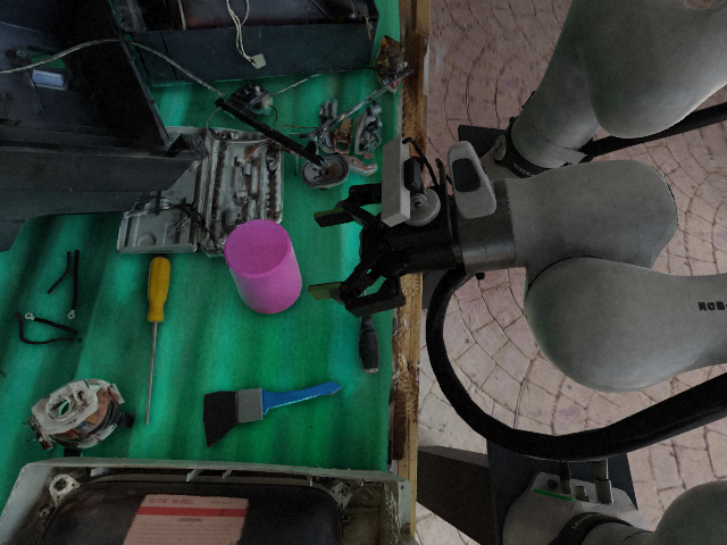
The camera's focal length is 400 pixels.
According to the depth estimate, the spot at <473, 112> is 1898mm from the camera.
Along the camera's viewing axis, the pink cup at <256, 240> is 552mm out.
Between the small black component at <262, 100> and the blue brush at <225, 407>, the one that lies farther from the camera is the small black component.
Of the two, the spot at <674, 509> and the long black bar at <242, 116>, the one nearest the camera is the spot at <674, 509>.
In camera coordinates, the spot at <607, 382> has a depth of 272mm.
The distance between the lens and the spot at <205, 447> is 577mm.
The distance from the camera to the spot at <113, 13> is 644mm.
